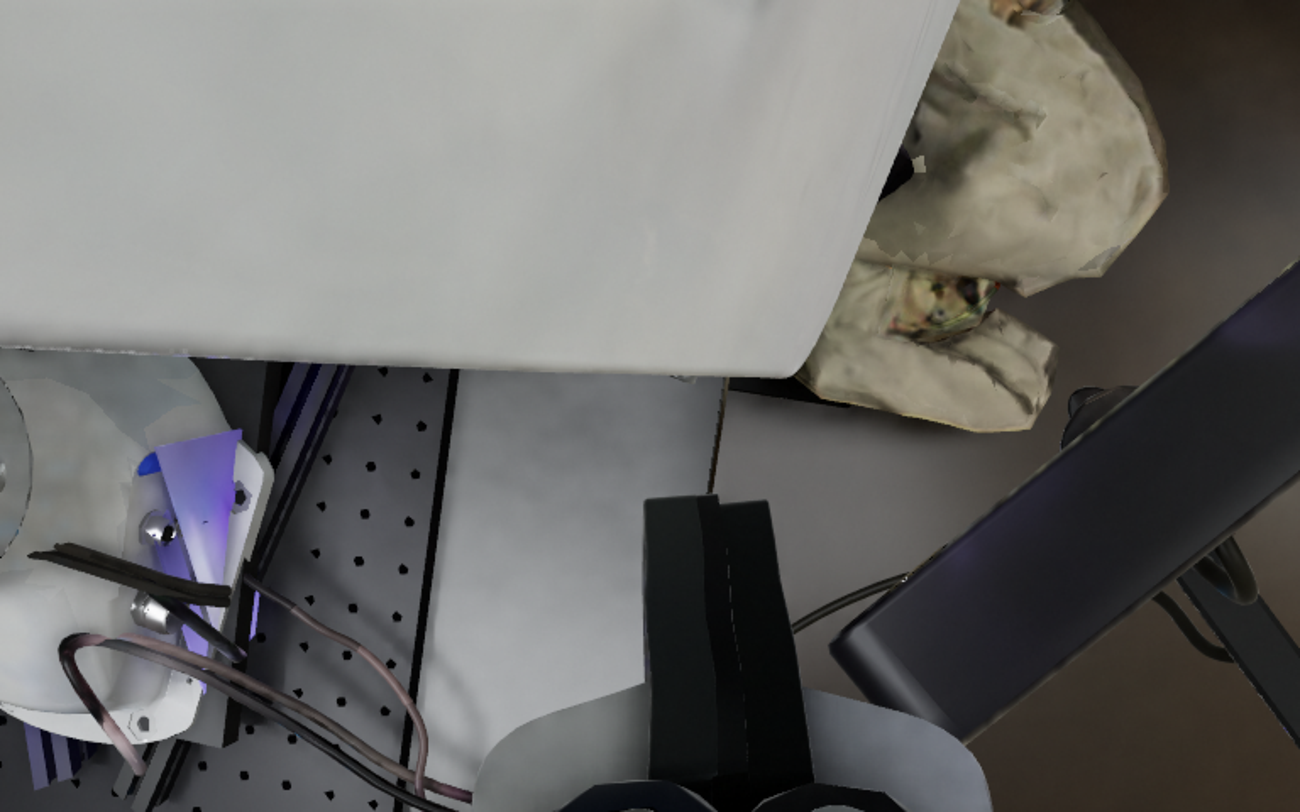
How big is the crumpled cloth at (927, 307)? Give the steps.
True size ~ 10.1 cm
Edge pixels: (885, 300), (981, 316)
Size in the image = sqrt((981 - 885)**2 + (316 - 300)**2) = 97 px
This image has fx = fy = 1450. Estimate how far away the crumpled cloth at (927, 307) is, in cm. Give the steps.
Depth = focal length * true size / size in the image = 1450 * 10.1 / 97 = 151.0 cm
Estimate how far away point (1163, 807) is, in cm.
171.1
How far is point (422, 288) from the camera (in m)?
0.110
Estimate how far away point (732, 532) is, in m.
0.122
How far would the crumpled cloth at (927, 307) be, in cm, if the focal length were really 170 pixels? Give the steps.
Depth = focal length * true size / size in the image = 170 * 10.1 / 97 = 17.7 cm
